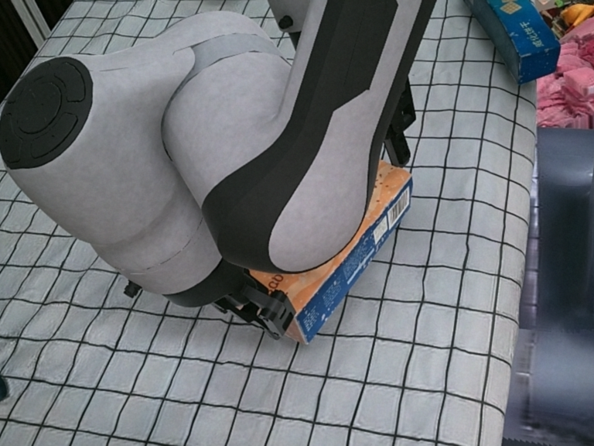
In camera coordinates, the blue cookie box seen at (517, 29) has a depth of 38.4 inches.
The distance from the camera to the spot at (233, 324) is 32.5 inches.
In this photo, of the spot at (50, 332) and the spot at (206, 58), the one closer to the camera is the spot at (206, 58).
